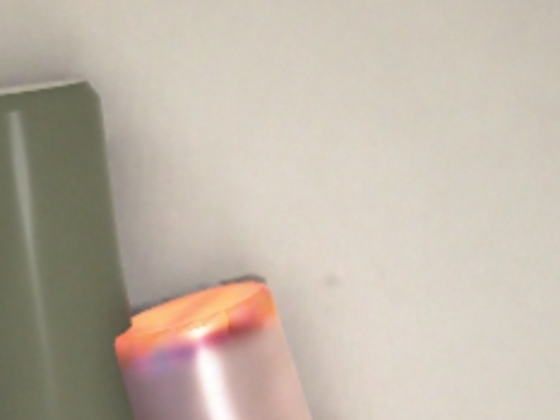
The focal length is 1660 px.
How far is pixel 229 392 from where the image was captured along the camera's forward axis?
7.04 inches

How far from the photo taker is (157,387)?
0.18 m

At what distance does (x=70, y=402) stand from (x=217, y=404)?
0.02 m

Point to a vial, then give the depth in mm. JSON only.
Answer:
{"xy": [56, 210], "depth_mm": 177}

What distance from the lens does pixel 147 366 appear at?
18.0 centimetres

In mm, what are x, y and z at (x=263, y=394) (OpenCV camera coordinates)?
(-2, 20, 181)

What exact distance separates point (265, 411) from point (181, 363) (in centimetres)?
1.1

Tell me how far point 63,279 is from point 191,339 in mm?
15

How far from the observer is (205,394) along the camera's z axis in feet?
0.59

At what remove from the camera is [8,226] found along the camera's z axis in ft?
0.58

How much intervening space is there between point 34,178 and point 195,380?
0.03 m

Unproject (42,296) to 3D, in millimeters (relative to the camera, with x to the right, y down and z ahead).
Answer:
(-26, 9, 177)

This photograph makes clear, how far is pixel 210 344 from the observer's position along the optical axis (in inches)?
7.01

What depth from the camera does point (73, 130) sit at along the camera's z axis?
178 millimetres

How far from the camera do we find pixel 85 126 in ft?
0.59
